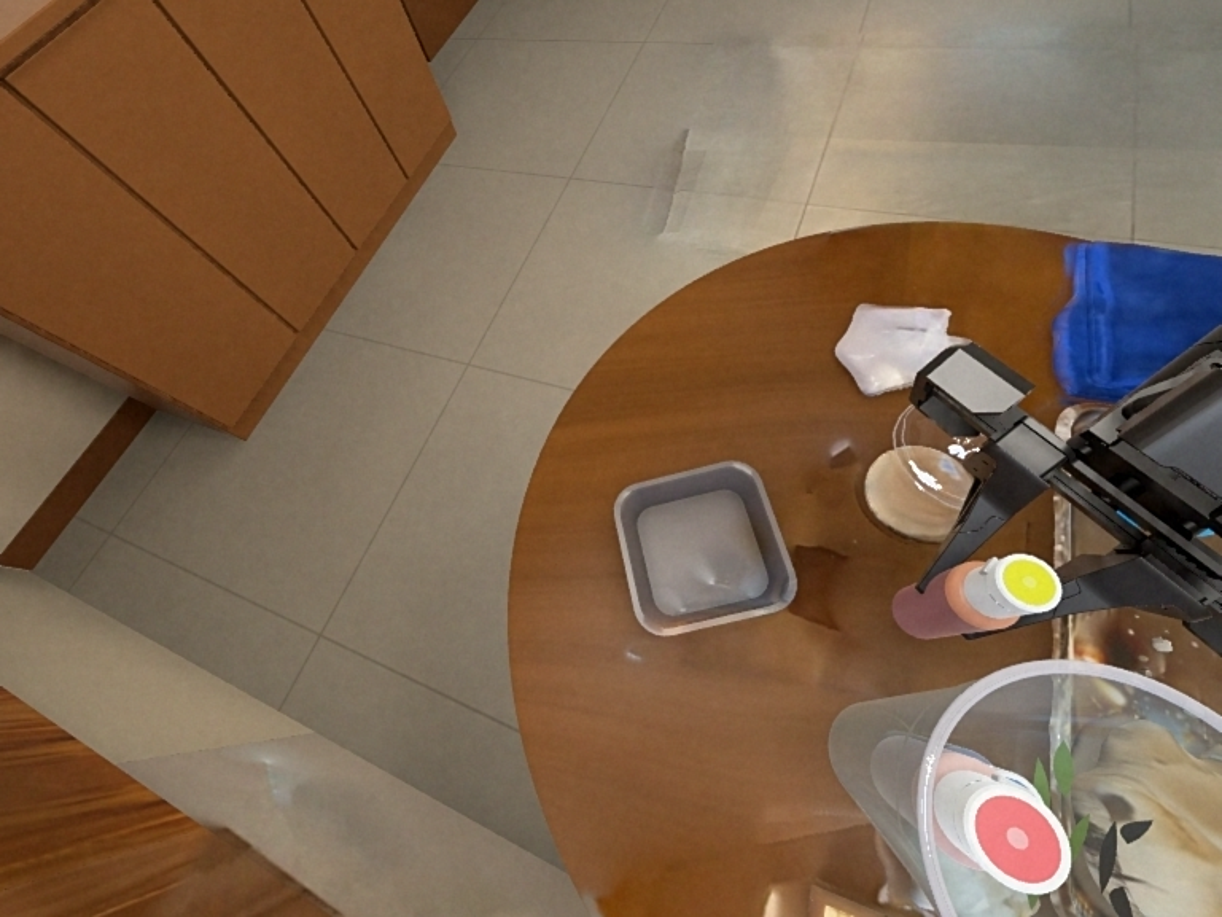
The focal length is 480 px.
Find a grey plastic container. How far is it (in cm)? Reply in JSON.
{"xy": [704, 530], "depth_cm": 34.5}
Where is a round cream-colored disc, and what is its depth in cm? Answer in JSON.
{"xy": [888, 505], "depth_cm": 32.9}
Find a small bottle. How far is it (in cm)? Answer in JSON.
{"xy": [944, 605], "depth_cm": 22.1}
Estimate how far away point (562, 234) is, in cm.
158.3
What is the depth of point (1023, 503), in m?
0.216
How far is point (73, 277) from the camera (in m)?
1.003
